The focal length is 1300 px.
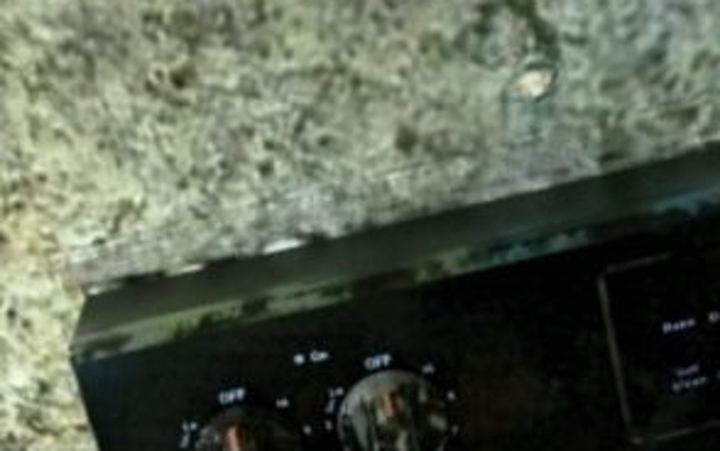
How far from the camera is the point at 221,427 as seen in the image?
0.621 m

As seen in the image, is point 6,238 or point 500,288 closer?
point 500,288

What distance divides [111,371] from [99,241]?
7.7cm

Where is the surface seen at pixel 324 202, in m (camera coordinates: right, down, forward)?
(-0.018, -0.012, 0.679)

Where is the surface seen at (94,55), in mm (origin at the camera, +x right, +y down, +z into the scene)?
(-126, -81, 630)

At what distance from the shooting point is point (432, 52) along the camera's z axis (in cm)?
64.5

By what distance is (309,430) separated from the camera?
2.115 ft

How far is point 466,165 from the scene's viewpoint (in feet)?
2.219

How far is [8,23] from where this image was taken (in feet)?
2.032

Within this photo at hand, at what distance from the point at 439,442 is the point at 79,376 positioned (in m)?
0.176

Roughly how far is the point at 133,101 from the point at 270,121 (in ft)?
0.220

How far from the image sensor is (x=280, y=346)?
63.4 cm

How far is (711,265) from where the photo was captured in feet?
2.064

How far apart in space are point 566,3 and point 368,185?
0.137 meters

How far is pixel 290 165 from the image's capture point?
26.27 inches
